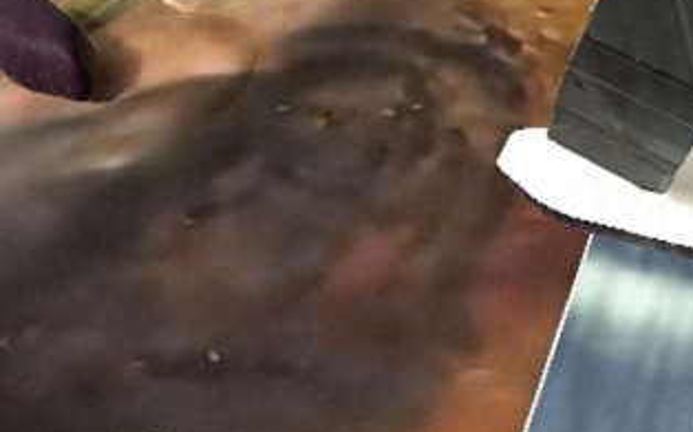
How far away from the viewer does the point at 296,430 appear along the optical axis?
0.905 feet

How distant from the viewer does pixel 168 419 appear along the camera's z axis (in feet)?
0.926

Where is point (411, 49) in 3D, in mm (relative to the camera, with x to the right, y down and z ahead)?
(18, -46, 385)

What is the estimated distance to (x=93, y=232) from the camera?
0.337 metres

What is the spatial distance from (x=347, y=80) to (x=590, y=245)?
102 mm

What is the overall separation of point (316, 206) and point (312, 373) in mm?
58

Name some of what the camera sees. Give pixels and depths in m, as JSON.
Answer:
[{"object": "large steel knife", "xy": [649, 384], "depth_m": 0.269}]

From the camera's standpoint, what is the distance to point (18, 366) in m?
0.300

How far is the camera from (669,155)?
25.3cm

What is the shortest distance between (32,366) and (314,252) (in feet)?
0.230

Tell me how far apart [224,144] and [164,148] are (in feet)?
0.053

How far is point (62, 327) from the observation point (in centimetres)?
31.0

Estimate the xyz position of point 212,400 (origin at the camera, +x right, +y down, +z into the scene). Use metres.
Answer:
(-0.028, 0.039, 0.286)

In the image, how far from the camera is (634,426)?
0.261 metres

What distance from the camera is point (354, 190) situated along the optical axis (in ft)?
1.107
